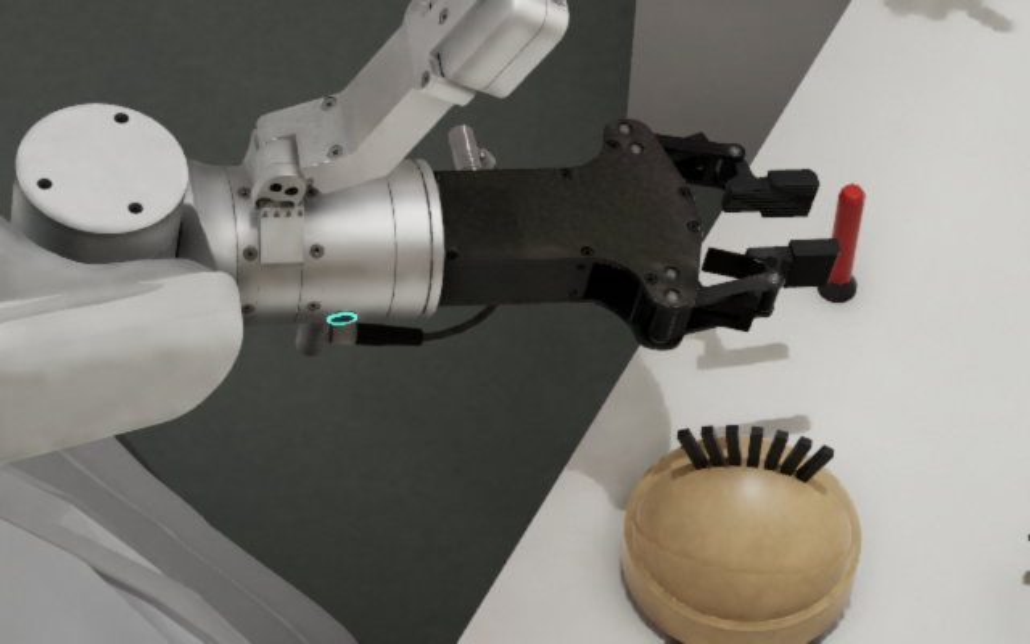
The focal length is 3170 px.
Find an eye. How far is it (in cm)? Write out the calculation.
Position in the image: (697, 567)
Endpoints: (623, 534), (861, 534)
Size in the image = 861 − 623 = 238 px
True size ≈ 8.8 cm
Distance from the camera = focal length × true size / size in the image = 3170 × 8.8 / 238 = 117.2 cm
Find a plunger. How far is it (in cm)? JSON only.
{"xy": [855, 200], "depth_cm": 122.5}
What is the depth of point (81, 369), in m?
1.016
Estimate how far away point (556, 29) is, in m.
1.021
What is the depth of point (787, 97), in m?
2.220
